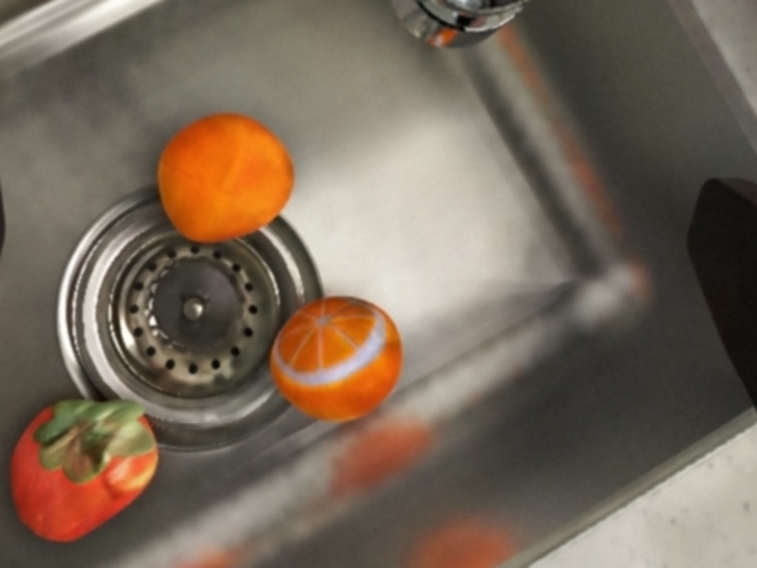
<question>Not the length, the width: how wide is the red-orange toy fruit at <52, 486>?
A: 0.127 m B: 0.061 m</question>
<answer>B: 0.061 m</answer>
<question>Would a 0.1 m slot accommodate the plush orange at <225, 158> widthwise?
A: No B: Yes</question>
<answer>B: Yes</answer>
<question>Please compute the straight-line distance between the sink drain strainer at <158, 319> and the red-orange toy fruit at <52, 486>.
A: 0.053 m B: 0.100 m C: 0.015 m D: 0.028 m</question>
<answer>B: 0.100 m</answer>
